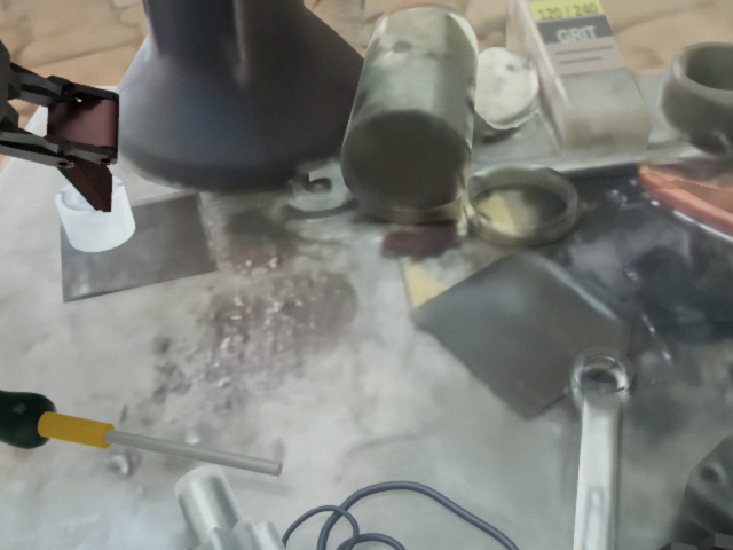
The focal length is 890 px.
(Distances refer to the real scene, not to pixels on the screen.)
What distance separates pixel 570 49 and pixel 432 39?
108mm

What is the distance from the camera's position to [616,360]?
1.350 ft

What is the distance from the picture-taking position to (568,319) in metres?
0.44

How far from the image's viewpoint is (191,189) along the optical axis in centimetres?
54.9

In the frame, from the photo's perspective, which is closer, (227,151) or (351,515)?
(351,515)

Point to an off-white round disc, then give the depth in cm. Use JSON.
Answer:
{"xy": [505, 83], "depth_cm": 58.9}

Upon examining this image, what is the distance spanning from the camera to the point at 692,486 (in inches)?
13.29

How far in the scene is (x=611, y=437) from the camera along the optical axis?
0.38 meters

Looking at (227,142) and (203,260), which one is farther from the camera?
(227,142)

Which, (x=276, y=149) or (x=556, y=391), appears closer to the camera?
(x=556, y=391)

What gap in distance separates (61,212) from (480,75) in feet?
0.94

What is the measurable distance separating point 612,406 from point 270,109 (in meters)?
0.27

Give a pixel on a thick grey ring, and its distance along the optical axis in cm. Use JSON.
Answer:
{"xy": [715, 105], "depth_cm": 53.9}

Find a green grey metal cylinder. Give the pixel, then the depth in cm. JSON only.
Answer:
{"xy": [392, 157], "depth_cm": 48.5}

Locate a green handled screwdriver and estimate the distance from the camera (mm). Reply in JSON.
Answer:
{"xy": [24, 416], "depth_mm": 386}

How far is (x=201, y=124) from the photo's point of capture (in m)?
0.54

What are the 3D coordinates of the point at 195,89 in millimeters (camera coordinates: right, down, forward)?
(-103, -112, 537)

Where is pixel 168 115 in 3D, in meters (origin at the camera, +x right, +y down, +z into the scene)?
(-0.121, -0.098, 0.545)

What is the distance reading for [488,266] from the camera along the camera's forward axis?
1.552ft

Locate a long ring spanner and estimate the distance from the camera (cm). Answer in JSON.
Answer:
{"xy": [601, 497], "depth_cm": 35.3}

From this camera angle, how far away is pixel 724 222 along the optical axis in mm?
488

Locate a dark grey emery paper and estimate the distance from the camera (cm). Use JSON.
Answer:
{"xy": [517, 339], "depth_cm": 42.9}
